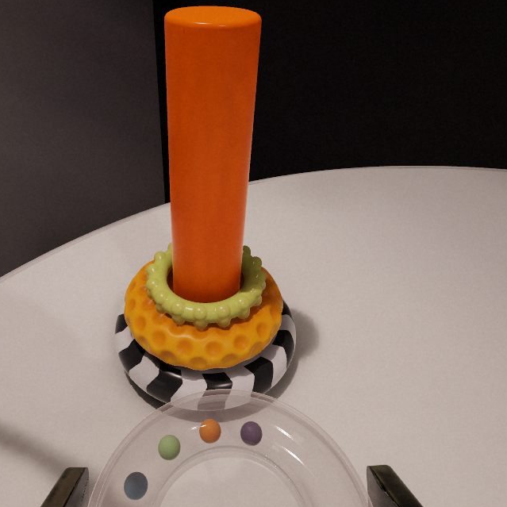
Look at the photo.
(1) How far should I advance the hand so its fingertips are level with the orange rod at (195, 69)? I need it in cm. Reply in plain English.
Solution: Ignoring sideways offset, the orange rod at (195, 69) is ahead of the fingertips along the approach axis by 1.5 centimetres.
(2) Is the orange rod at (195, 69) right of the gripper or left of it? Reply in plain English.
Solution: The side of the gripper that the orange rod at (195, 69) is on is the left.
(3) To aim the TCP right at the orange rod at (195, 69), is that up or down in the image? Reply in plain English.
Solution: For pointing at the orange rod at (195, 69), the required shift in the wrist image is up.
